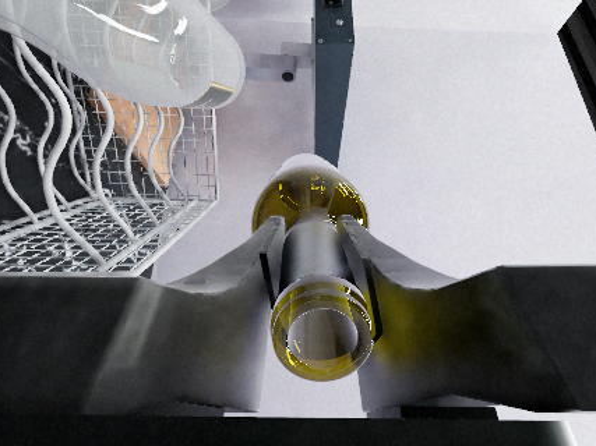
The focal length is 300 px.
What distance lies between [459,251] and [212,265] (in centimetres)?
58.3

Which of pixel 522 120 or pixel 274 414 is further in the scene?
pixel 522 120

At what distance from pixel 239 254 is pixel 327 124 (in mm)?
382

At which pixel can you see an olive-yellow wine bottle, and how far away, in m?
(313, 198), 0.156 m

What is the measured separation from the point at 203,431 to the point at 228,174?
2.019ft

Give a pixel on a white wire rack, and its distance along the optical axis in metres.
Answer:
[48,174], 0.171 metres

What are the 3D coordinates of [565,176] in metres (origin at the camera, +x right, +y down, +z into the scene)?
(0.573, -0.100, 0.637)

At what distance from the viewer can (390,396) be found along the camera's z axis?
0.07 metres

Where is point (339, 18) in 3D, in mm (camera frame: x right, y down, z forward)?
(46, -224, 332)

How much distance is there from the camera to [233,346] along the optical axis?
68mm

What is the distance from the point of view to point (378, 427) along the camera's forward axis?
0.073 feet

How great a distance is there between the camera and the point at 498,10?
0.76 meters

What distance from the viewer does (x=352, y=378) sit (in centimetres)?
48.2

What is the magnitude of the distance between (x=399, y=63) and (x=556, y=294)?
857 millimetres

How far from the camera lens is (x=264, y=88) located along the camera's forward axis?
70.3 cm

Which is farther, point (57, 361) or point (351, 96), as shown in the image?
point (351, 96)

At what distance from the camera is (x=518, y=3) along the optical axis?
2.438 feet

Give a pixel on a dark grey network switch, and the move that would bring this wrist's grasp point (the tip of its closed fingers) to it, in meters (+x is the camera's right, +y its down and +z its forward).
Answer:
[332,94], offset (0.038, -0.158, 0.247)

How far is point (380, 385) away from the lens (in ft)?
0.26
